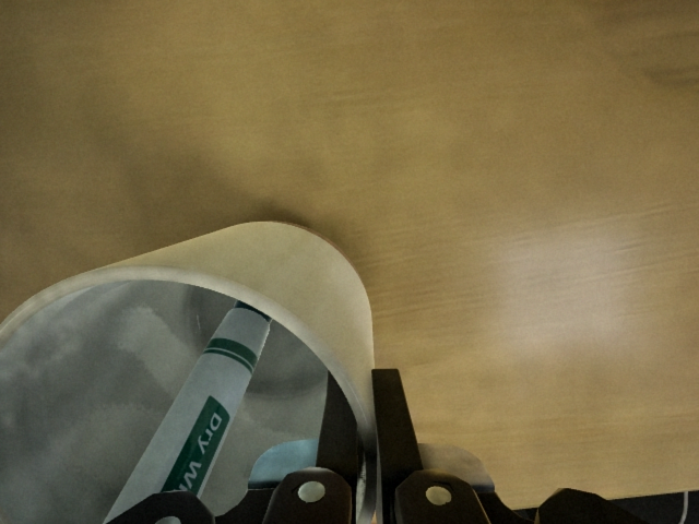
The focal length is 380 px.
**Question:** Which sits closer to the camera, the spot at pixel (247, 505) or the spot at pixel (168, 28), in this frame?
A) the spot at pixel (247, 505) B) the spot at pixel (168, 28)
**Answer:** A) the spot at pixel (247, 505)

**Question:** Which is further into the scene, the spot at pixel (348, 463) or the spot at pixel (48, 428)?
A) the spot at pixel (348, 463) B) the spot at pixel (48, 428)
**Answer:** B) the spot at pixel (48, 428)

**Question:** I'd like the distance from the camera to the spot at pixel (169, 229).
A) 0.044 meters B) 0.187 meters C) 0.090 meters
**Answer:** B) 0.187 meters

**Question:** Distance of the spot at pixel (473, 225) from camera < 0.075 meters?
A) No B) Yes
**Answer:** A) No

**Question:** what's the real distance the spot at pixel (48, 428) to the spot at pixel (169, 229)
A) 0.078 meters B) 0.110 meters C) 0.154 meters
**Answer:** B) 0.110 meters

